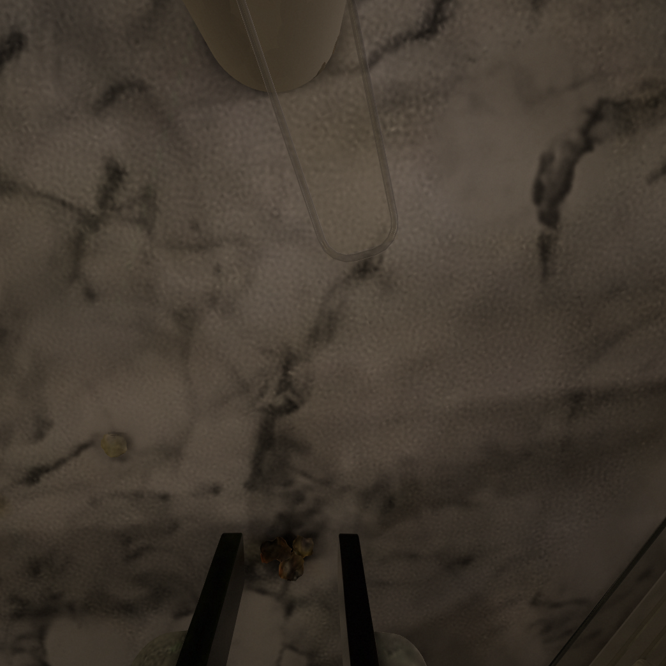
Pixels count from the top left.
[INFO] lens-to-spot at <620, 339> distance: 114 mm
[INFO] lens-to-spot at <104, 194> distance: 85 mm
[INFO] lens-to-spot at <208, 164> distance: 86 mm
